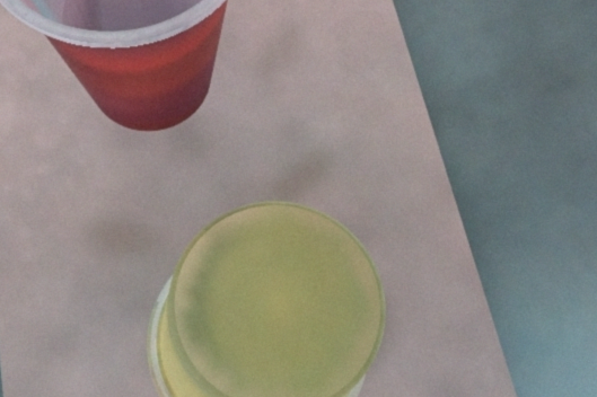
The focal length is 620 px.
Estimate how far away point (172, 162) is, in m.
0.230
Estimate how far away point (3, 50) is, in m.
0.243
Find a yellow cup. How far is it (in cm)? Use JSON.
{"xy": [234, 350], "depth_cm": 13.0}
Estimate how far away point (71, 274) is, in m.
0.218
